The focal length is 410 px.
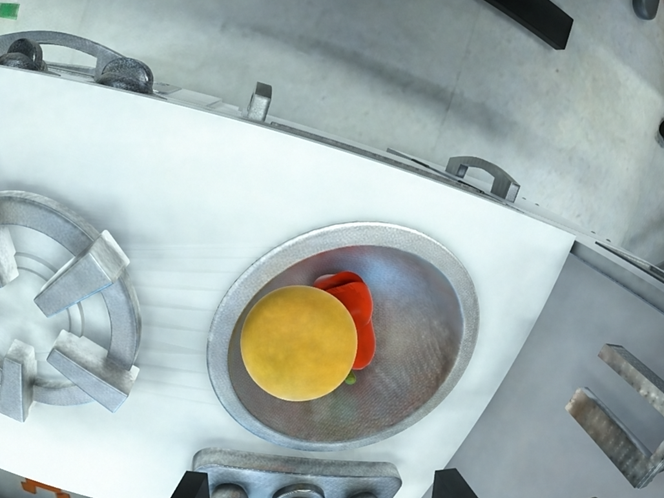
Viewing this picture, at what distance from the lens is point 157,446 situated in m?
0.236

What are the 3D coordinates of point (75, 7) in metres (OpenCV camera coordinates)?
(-0.386, -0.365, 0.464)

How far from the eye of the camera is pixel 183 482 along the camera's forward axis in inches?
4.19

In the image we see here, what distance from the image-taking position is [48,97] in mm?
150

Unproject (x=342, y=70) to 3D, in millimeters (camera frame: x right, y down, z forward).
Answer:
(18, -272, 592)

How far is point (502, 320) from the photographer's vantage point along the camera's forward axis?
25.1 centimetres

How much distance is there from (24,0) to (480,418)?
2.626ft

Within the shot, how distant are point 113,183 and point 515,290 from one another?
0.236 metres

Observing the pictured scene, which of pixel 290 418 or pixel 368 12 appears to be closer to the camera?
pixel 290 418

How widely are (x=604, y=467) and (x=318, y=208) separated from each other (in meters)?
0.214

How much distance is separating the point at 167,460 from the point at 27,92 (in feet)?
0.790

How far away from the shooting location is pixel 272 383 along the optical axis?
199 millimetres

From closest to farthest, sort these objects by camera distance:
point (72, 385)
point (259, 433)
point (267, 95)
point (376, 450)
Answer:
1. point (72, 385)
2. point (259, 433)
3. point (376, 450)
4. point (267, 95)

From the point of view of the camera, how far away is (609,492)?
0.533ft

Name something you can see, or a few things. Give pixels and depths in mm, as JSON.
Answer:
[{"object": "dark grey knob", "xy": [15, 53], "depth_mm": 170}]

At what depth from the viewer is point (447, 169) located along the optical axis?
479 mm

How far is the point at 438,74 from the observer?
0.623m

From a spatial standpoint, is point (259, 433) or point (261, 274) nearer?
point (261, 274)
